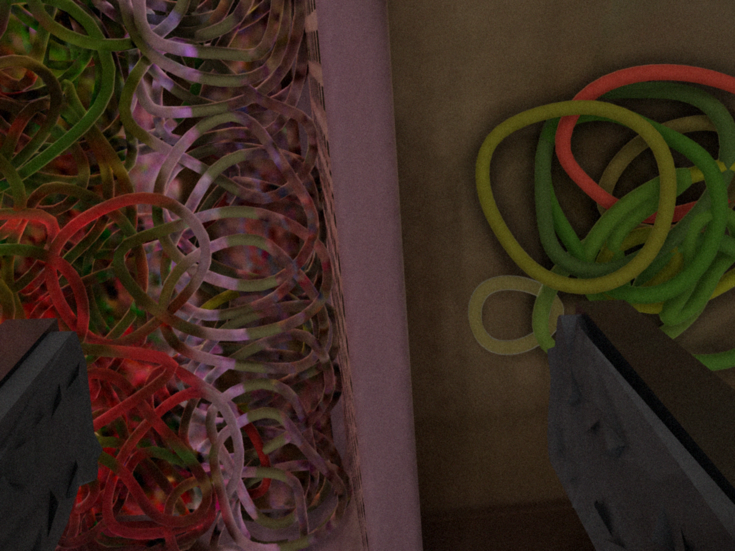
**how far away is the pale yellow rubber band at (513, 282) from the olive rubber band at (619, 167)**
around 3.0 centimetres

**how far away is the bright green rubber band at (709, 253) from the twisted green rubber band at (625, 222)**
around 1.6 centimetres

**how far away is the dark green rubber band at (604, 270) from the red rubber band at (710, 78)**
around 3.8 centimetres

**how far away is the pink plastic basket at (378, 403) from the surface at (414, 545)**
around 2.6 centimetres

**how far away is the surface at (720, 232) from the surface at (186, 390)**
around 10.3 centimetres

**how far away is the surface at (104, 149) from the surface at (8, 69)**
around 2.3 centimetres

